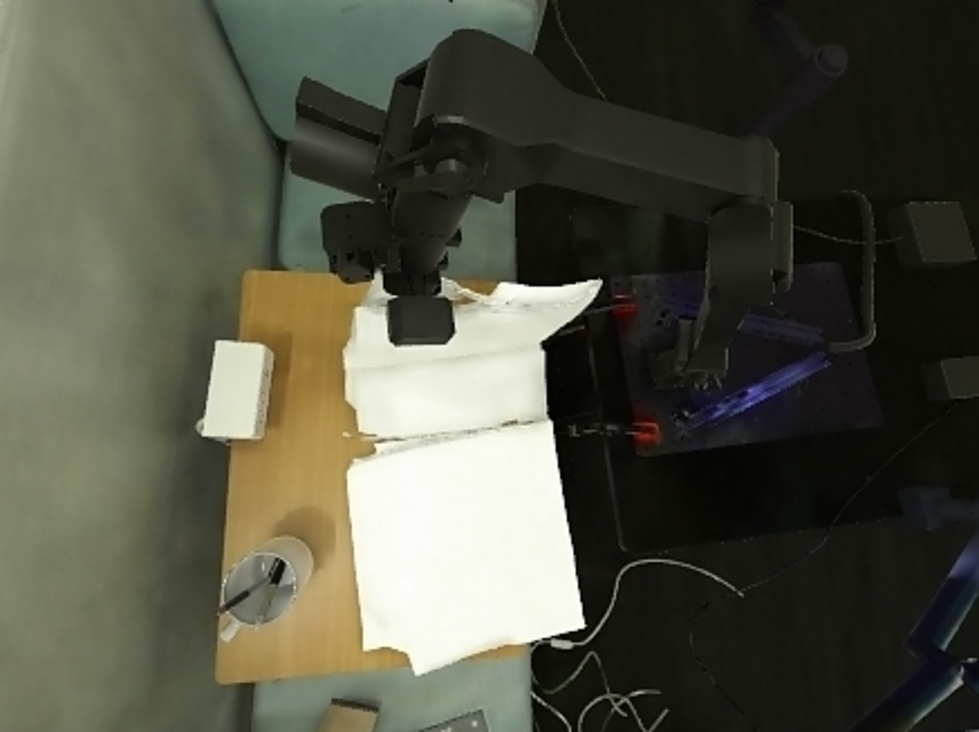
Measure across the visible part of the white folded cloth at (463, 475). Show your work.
Actual size ≈ 36.5 cm
Edge pixels: (347, 471), (560, 479)
Size in the image = √((560 - 347)² + (479 - 471)²) = 213 px
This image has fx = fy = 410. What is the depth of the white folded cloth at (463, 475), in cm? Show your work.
Depth = focal length · actual size / size in the image = 410 · 36.5 / 213 = 70.3 cm
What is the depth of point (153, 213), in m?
0.605
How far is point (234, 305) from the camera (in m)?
0.864
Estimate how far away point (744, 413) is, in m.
0.682
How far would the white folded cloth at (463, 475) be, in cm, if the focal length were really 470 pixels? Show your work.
Depth = focal length · actual size / size in the image = 470 · 36.5 / 213 = 80.5 cm
